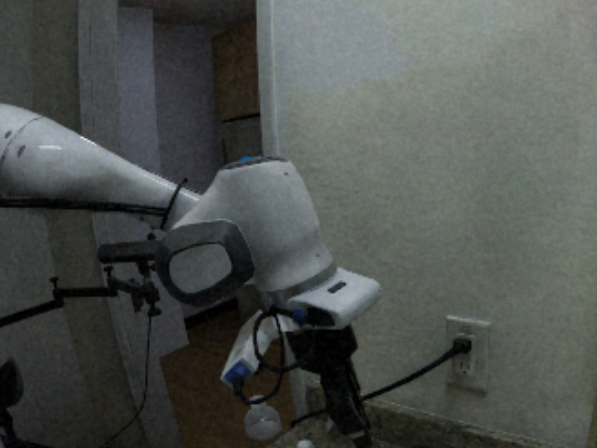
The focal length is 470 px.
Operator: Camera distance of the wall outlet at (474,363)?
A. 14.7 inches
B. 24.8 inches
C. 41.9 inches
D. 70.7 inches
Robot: B
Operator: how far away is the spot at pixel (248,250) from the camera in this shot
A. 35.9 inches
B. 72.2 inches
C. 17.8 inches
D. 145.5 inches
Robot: C
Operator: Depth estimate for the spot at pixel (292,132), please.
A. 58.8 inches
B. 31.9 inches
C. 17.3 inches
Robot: B
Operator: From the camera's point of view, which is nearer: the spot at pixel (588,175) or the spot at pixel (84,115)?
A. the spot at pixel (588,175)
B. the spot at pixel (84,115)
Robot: A
